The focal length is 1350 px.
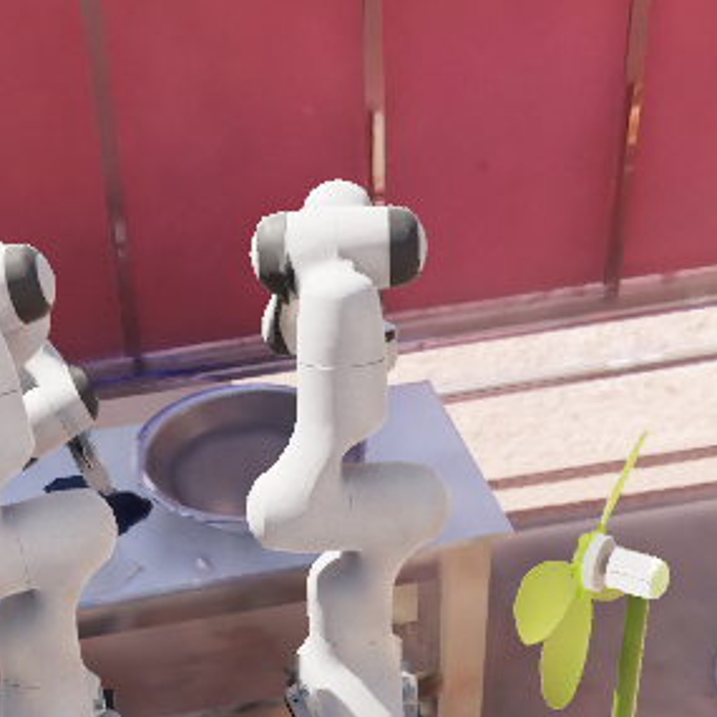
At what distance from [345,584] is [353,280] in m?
0.399

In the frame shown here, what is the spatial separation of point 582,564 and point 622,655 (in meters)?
0.158

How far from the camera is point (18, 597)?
1697mm

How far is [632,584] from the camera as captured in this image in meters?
1.734

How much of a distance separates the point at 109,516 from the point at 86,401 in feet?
1.304

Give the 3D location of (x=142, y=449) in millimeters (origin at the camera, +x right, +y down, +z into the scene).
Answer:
(-371, 155, 2285)

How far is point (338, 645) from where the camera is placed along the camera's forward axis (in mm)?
1774

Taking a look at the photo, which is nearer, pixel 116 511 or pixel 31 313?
pixel 31 313

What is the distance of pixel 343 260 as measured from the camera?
1.670 metres

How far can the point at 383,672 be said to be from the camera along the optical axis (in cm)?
179.1

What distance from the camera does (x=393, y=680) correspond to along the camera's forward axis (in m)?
1.796

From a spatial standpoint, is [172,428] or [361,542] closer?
[361,542]

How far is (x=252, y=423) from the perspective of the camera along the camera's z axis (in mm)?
2431

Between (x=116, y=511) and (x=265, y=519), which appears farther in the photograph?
(x=116, y=511)

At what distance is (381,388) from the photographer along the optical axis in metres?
1.653

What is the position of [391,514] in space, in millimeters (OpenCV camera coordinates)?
(40, 193, 1666)

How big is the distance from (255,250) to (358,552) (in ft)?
1.335
